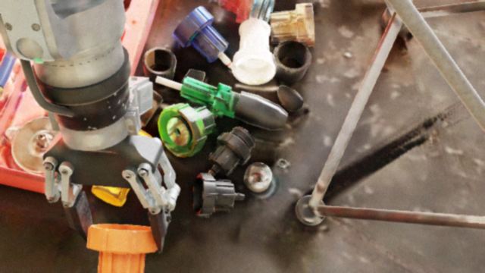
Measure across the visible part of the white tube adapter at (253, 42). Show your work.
Real size ≈ 8.2 cm
Edges: (253, 19), (253, 84)
Apparent size = 84 - 19 = 65 px
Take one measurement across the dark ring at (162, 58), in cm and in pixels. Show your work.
Real size ≈ 4.8 cm
Edges: (159, 47), (159, 86)
Apparent size = 86 - 47 = 39 px
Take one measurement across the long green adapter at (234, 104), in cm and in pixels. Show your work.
Real size ≈ 16.2 cm
Edges: (156, 78), (285, 121)
Apparent size = √((285 - 156)² + (121 - 78)²) = 136 px
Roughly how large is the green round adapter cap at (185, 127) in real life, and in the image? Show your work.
Real size ≈ 6.0 cm
Edges: (161, 112), (205, 140)
Apparent size = √((205 - 161)² + (140 - 112)²) = 52 px
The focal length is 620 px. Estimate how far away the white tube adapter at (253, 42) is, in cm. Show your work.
Distance = focal length × real size / apparent size = 620 × 8.2 / 65 = 78.2 cm
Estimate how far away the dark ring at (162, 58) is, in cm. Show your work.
Distance = focal length × real size / apparent size = 620 × 4.8 / 39 = 76.3 cm
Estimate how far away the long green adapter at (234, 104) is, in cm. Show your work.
Distance = focal length × real size / apparent size = 620 × 16.2 / 136 = 73.9 cm
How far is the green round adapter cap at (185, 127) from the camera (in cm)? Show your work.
Distance = focal length × real size / apparent size = 620 × 6.0 / 52 = 71.5 cm
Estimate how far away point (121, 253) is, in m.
0.534
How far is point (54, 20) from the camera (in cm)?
36.2
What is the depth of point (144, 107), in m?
0.519
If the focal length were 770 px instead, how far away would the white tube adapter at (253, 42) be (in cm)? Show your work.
Distance = focal length × real size / apparent size = 770 × 8.2 / 65 = 97.1 cm
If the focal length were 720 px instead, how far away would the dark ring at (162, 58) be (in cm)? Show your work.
Distance = focal length × real size / apparent size = 720 × 4.8 / 39 = 88.6 cm
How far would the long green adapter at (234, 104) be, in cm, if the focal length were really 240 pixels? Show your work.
Distance = focal length × real size / apparent size = 240 × 16.2 / 136 = 28.6 cm
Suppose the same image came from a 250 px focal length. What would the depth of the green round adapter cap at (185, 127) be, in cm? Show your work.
Distance = focal length × real size / apparent size = 250 × 6.0 / 52 = 28.8 cm
